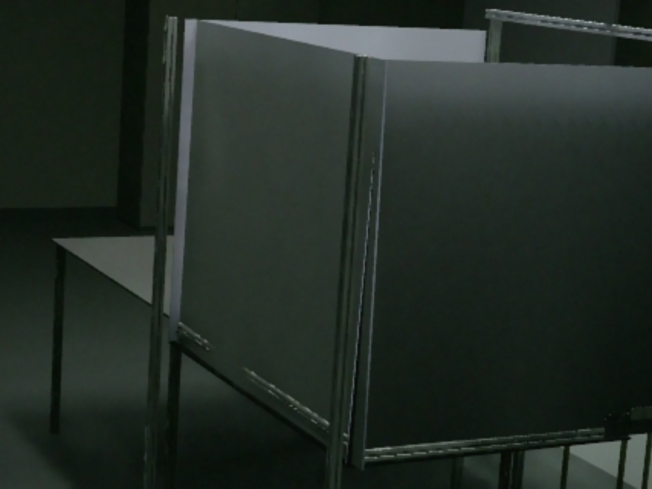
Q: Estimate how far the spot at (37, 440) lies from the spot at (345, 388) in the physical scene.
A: About 2.58 metres.
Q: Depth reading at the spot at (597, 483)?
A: About 6.10 metres.
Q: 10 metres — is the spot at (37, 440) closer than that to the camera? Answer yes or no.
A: Yes.
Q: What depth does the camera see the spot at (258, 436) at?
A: About 6.39 metres.
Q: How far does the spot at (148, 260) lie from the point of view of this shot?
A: About 5.84 metres.
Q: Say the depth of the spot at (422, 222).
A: About 3.88 metres.
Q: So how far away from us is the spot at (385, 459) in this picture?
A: About 3.99 metres.
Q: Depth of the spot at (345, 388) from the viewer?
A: About 3.87 metres.
